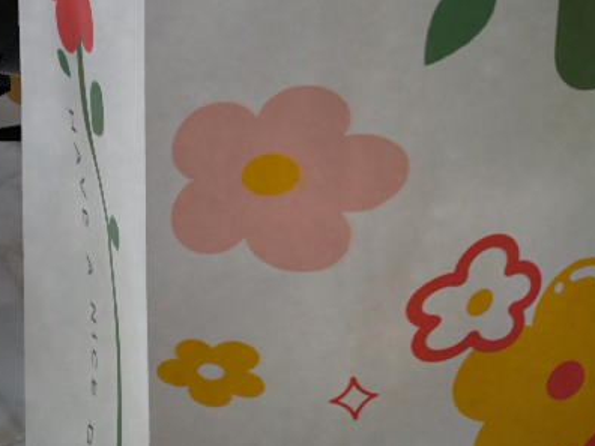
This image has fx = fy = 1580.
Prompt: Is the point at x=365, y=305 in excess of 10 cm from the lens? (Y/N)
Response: Y

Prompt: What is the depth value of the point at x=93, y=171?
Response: Approx. 39.7 cm

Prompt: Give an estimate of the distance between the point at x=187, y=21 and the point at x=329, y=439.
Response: Approx. 10.4 cm

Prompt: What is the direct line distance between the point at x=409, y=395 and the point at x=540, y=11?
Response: Approx. 9.4 cm

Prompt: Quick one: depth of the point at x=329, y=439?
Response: Approx. 36.4 cm

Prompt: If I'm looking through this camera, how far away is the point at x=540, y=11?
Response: Approx. 33.2 cm

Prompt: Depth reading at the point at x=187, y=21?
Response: Approx. 32.4 cm

